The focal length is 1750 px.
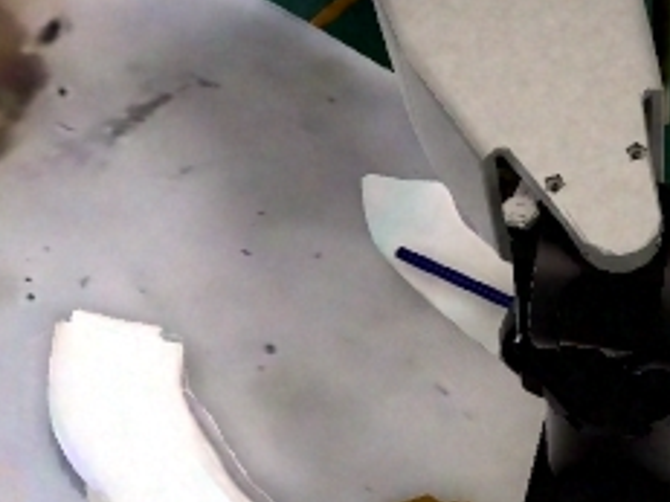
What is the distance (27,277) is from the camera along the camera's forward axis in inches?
40.46

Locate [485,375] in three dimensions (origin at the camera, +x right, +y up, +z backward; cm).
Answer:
(8.1, -6.7, -94.7)

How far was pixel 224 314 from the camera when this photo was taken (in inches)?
39.11

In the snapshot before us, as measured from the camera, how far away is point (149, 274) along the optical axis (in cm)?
101.8

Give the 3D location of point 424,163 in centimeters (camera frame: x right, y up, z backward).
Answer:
(5.3, 5.1, -104.7)

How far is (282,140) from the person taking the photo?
3.518ft

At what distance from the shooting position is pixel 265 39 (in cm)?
112.9

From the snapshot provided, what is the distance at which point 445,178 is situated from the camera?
0.71m

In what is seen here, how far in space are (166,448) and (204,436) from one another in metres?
0.02

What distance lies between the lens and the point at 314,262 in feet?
3.31

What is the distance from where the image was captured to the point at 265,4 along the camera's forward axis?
45.26 inches

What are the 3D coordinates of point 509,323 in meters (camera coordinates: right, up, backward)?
(0.065, -0.027, -0.662)

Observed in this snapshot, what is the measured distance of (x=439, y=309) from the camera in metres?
0.98
